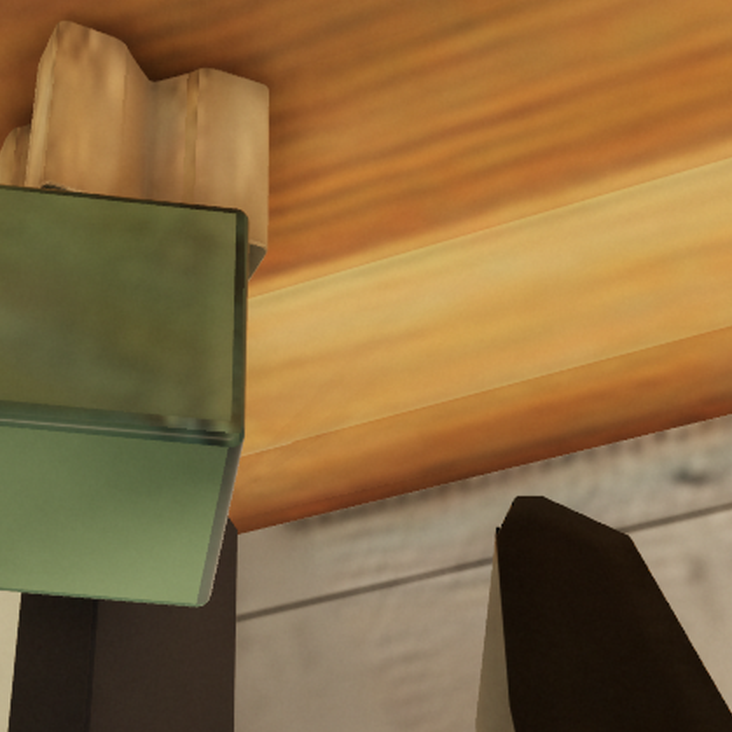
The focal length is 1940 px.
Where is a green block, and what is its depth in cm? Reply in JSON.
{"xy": [135, 456], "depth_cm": 17.7}
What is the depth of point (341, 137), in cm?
21.8
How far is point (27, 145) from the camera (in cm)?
21.4
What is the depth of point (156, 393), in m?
0.176
